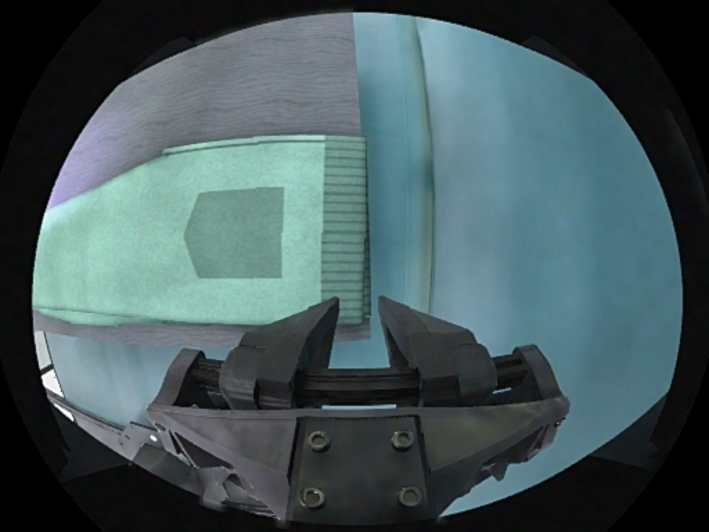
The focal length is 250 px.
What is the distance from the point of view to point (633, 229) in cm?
7.8

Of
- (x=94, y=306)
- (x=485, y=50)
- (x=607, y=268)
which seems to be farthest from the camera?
(x=485, y=50)

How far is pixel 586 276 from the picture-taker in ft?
0.380

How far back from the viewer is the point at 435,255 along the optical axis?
301 millimetres

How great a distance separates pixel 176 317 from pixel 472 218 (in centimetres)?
29.4

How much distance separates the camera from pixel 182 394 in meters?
0.069

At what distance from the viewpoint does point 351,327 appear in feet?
0.650

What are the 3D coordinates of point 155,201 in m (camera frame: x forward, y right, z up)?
(0.154, -0.160, 0.052)

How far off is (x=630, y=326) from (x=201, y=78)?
1.215ft

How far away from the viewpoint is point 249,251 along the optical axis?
0.563 feet

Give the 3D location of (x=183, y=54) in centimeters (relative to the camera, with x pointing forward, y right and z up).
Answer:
(14.6, -17.1, 21.1)

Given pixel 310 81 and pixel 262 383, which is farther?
pixel 310 81

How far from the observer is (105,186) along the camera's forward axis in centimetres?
14.2

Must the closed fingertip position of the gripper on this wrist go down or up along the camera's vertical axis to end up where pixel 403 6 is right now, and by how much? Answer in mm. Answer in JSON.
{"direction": "up", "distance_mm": 43}

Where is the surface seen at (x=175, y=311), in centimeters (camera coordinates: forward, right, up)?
(16.5, -14.4, -3.6)

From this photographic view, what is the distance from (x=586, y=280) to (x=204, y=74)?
347 mm

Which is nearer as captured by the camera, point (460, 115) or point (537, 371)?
point (537, 371)

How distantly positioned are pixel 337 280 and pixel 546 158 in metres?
0.189

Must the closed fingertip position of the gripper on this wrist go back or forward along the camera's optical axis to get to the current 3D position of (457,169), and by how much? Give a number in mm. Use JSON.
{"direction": "forward", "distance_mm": 95}

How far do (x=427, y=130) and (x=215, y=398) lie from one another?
0.351 meters

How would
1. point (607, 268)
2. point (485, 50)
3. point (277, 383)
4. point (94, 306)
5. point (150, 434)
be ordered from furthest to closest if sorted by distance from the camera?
point (150, 434) → point (485, 50) → point (94, 306) → point (607, 268) → point (277, 383)

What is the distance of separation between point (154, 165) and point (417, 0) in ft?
0.753

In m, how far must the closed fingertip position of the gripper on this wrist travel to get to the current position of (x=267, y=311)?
0.069

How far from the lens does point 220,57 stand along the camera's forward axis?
0.155 metres

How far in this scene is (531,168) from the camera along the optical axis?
15.9 centimetres

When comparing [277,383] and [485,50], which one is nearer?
[277,383]

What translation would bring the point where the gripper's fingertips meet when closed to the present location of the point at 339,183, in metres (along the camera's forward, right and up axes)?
(0.015, -0.013, 0.085)
